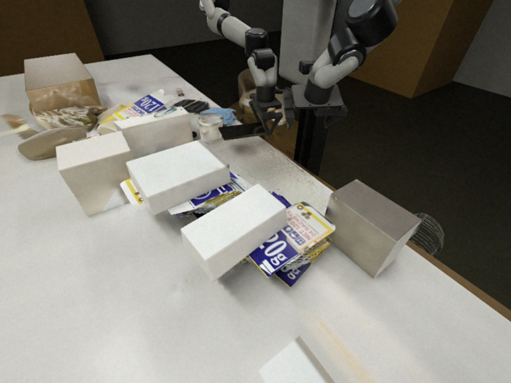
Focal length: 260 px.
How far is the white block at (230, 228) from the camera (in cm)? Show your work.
Actual span ≈ 18.2 cm
Endpoints: (193, 258), (273, 196)
Span in the image = √((273 − 193)² + (258 − 196)²) = 101 px
Depth = focal length × actual span ÷ span in the image = 260 × 18.2 ÷ 101 = 46.9 cm
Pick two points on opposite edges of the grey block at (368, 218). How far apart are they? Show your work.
Actual span ≈ 15.1 cm
Endpoints: (344, 253), (384, 196)
Span in the image = √((384 − 344)² + (253 − 196)²) = 70 px
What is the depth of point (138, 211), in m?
0.660
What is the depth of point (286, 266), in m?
0.514
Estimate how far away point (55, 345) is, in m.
0.433
